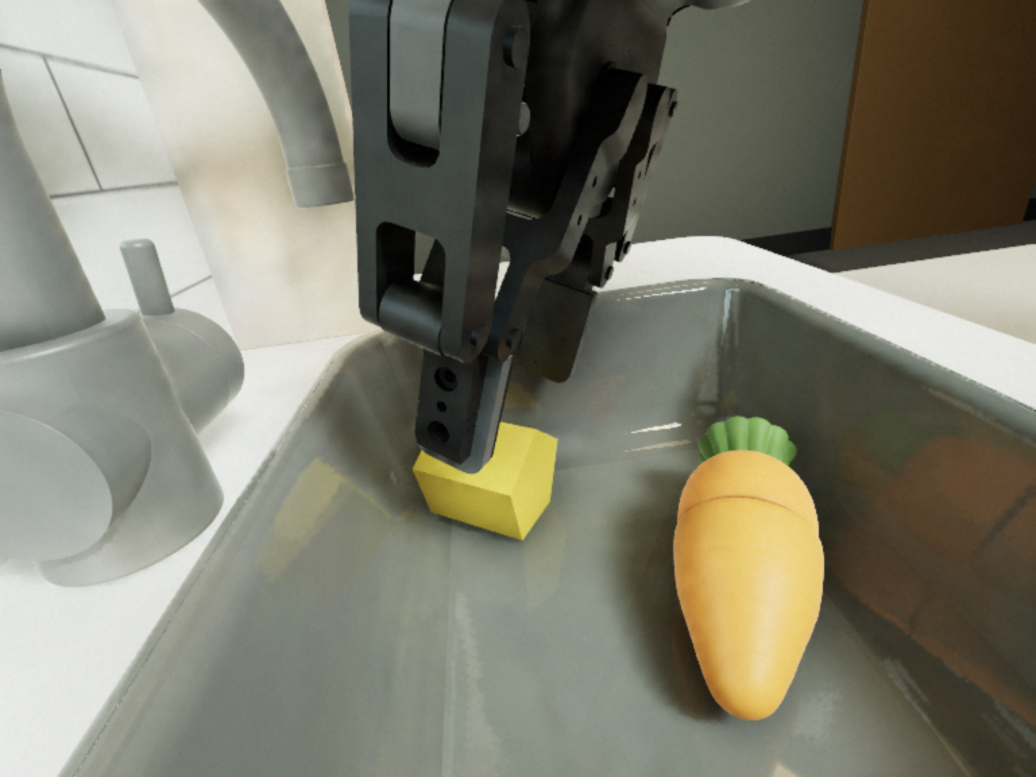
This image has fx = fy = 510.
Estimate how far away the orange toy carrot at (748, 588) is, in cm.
11.3
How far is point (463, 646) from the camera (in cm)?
14.7
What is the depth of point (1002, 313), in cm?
46.5
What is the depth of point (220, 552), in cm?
9.9
